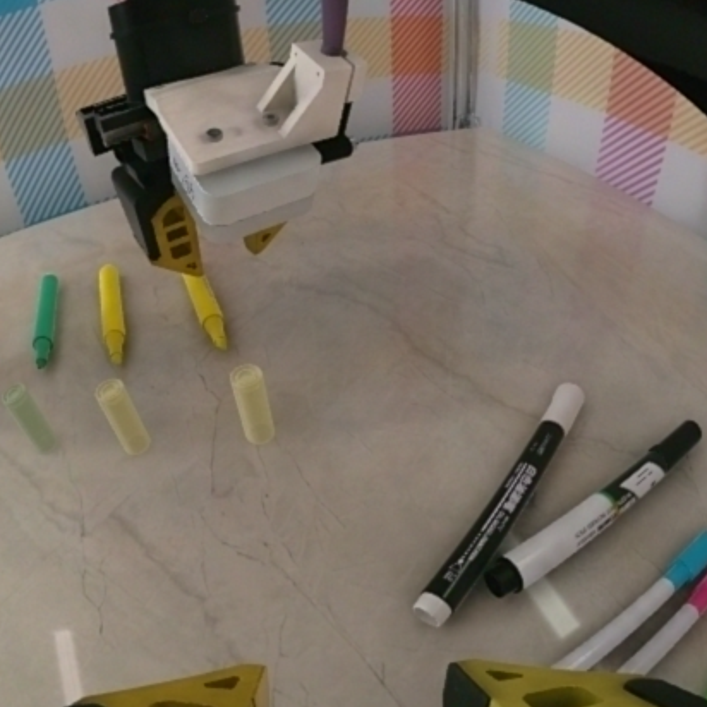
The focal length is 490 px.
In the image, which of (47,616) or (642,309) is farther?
(642,309)

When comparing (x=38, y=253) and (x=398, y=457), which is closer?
(x=398, y=457)

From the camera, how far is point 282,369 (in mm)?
277

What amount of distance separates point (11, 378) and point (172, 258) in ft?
0.550

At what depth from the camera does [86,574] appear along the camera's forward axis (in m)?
0.180

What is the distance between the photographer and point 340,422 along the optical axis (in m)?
0.247

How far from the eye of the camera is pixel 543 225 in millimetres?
405

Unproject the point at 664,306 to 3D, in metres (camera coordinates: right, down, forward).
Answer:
(0.234, -0.034, 0.315)

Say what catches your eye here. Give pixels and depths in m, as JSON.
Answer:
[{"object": "green marker", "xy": [43, 321], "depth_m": 0.297}, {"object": "yellow marker", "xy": [110, 316], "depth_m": 0.297}, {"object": "black marker", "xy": [541, 452], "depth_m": 0.210}]

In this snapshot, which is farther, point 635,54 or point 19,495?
point 19,495

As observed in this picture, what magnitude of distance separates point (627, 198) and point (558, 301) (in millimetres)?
248

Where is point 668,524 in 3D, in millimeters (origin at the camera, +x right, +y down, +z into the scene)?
(151, 81, 190)

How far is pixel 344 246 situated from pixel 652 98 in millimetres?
371

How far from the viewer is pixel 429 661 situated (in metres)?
0.157

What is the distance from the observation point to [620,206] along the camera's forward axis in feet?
1.450

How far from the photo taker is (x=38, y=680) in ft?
0.457

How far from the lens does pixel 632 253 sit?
14.62 inches

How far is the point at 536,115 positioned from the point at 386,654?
625mm
